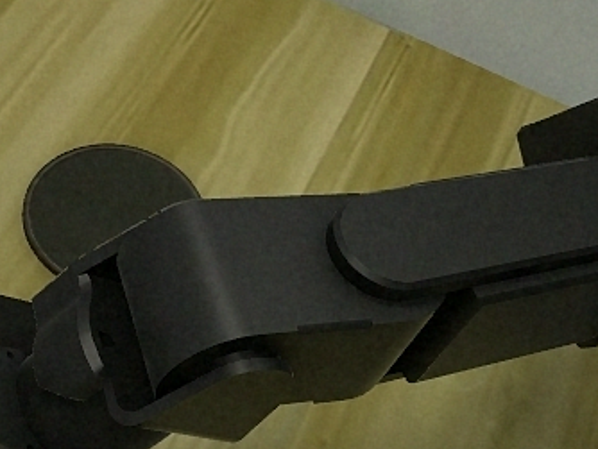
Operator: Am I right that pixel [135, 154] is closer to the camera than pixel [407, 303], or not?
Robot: No
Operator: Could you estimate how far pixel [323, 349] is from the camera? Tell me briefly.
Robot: Looking through the camera, pixel [323, 349] is about 43.9 centimeters away.
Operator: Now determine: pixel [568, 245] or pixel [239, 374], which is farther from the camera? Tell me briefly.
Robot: Ranking pixel [568, 245] and pixel [239, 374] by depth, the farther comes out as pixel [568, 245].
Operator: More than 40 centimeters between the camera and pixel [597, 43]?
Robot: Yes
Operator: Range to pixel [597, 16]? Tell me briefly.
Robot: In camera coordinates, pixel [597, 16] has a depth of 84.8 centimeters.
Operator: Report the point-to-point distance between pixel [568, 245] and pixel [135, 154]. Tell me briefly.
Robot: The direct distance between pixel [568, 245] and pixel [135, 154] works out to 35.4 centimeters.
